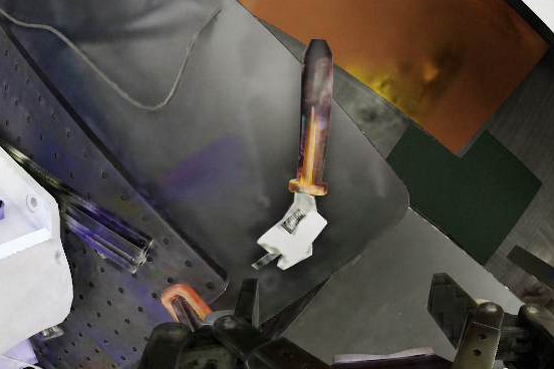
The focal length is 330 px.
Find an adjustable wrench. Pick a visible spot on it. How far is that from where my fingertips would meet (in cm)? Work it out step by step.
Where the fingertips would meet: pixel (343, 283), depth ≈ 16.6 cm
Adjustable wrench: pixel (309, 166), depth ≈ 22.5 cm
Forward = object depth - fingertip depth = 22.5 - 16.6 = 5.9 cm
Right of the fingertips ≈ -1.0 cm
Down from the fingertips ≈ -6.7 cm
Straight-line distance = √(forward² + right² + down²) = √(5.9² + (-1.0)² + (-6.7)²) = 9.0 cm
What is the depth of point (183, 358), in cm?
10.1
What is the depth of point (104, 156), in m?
0.25
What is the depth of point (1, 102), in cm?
25.1
